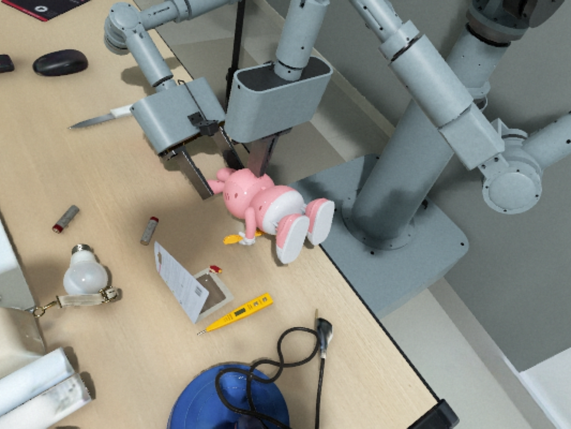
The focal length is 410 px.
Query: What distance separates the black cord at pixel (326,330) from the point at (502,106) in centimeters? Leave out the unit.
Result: 92.7
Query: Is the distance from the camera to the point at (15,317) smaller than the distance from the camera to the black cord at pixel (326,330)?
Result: yes
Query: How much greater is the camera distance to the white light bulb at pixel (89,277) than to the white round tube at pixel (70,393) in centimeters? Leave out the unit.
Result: 7.5
